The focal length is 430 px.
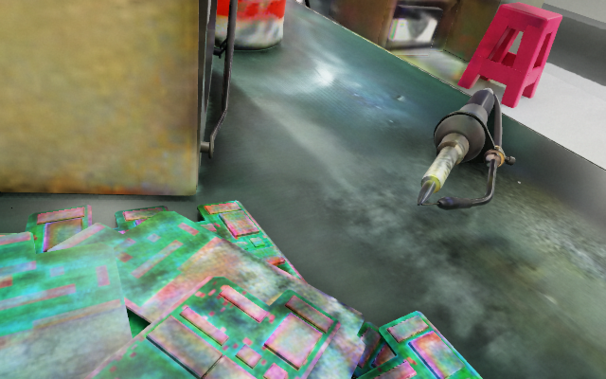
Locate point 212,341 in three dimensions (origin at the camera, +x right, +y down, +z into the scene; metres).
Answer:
(-0.023, 0.039, 0.108)

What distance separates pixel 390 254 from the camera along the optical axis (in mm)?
169

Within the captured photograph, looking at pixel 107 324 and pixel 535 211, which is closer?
pixel 107 324

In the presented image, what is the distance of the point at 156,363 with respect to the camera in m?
0.100

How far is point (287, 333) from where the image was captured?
0.377ft

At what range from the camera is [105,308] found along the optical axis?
110mm

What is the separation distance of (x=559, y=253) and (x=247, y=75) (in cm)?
21.1

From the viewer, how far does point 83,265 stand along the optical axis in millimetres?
119

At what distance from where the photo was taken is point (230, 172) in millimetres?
196

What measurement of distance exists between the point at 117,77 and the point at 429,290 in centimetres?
13.1

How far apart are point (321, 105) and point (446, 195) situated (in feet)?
0.333

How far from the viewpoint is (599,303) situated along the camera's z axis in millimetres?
165

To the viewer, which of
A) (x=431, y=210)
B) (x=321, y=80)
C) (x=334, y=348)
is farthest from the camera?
(x=321, y=80)

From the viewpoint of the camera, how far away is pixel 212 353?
10.4 centimetres

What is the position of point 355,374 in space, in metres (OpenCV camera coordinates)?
(0.015, 0.051, 0.118)

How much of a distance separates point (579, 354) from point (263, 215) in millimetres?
122

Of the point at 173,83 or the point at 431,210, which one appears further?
the point at 431,210
